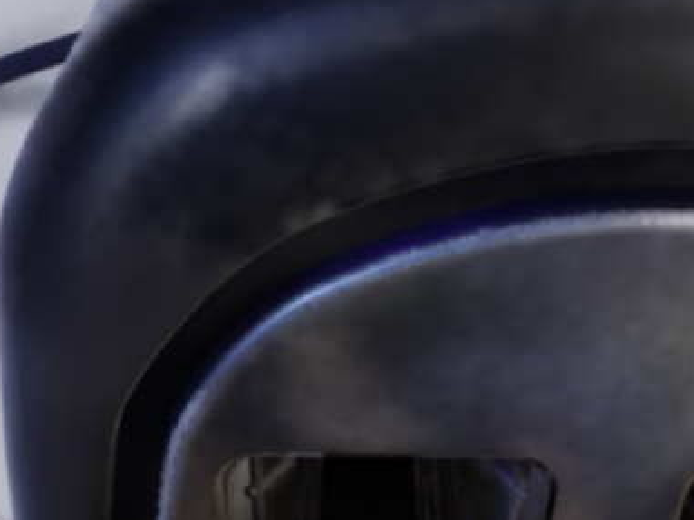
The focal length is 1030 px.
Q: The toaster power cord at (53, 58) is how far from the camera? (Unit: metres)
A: 0.291
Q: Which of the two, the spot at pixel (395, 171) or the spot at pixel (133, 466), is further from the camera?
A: spot at pixel (133, 466)
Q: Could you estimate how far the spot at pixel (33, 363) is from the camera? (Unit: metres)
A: 0.108
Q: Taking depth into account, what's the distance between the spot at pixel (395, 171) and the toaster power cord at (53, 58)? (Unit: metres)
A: 0.221
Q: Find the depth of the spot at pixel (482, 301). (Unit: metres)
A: 0.099
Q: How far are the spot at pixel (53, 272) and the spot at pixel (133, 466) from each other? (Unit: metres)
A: 0.028
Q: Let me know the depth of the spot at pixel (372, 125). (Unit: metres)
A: 0.091
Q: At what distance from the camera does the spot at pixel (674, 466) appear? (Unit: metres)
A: 0.111
